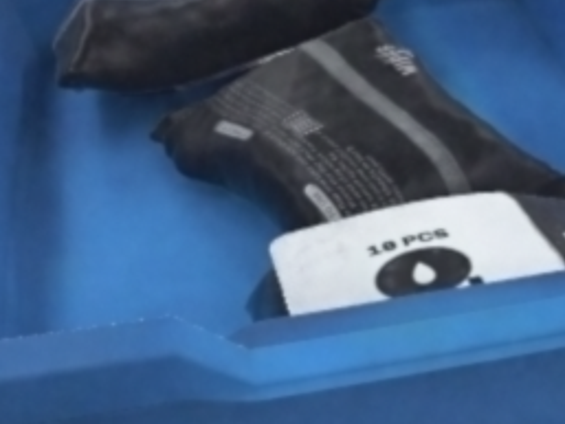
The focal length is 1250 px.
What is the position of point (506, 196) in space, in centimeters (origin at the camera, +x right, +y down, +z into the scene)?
(5.6, -0.4, 30.7)

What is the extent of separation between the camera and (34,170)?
419mm

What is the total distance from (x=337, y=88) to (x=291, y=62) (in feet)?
0.088

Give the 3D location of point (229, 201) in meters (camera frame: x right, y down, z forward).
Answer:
(-0.016, -0.003, 0.390)

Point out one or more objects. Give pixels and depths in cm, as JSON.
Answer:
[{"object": "black package", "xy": [126, 20], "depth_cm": 42.1}]

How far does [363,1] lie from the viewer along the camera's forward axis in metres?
0.414

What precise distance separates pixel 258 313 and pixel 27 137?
15.4 centimetres

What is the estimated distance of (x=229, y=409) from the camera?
235 mm

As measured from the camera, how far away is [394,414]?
24.3 cm

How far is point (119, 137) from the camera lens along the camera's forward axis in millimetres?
432

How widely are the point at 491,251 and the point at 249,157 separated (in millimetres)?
103

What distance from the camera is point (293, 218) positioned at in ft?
1.132

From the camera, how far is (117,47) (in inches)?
16.42

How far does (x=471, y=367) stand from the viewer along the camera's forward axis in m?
0.236
